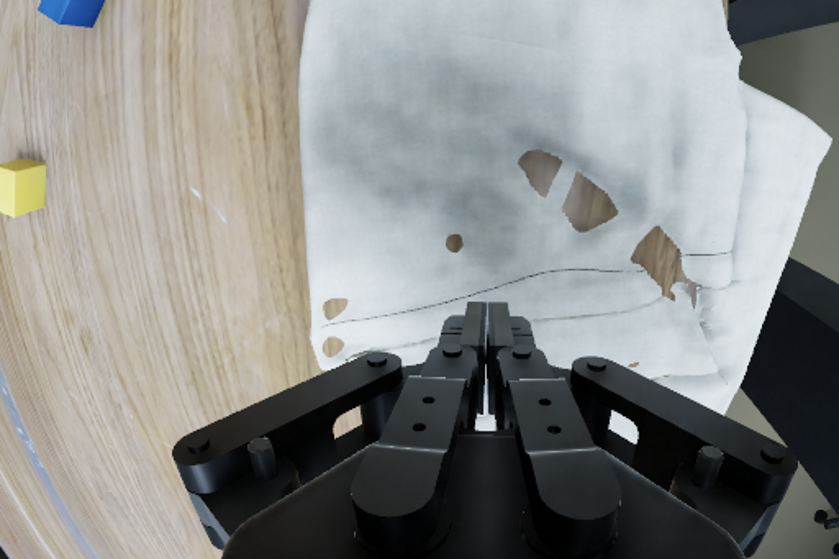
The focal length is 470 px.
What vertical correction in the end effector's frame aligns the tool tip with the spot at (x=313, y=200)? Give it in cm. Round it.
up 4 cm
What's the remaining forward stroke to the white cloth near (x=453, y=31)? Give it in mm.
34 mm
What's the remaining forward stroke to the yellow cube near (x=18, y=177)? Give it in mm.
22 mm
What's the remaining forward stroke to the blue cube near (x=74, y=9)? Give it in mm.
25 mm
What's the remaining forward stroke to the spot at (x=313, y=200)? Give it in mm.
39 mm
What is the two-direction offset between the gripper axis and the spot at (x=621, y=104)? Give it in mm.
right 50 mm, up 79 mm
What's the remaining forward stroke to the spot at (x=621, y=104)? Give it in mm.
33 mm
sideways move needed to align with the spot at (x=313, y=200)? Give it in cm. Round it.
left 7 cm
